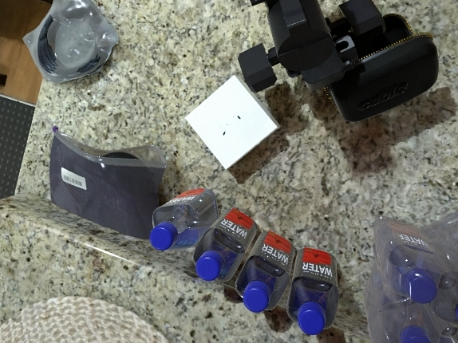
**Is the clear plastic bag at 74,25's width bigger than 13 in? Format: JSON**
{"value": false}

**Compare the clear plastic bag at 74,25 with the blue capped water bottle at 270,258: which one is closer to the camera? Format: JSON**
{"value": "blue capped water bottle"}

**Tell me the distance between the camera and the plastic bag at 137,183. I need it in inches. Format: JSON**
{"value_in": 25.9}

